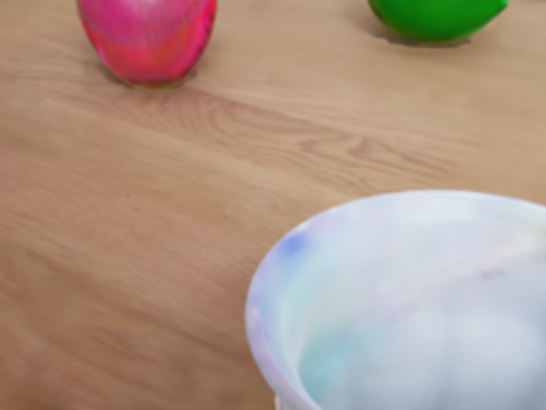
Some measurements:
From the lens, point x=90, y=86 is about seventeen inches away.
From the lens, the red apple seen at x=158, y=19 is about fifteen inches away.
From the lens, point x=266, y=248 is about twelve inches away.
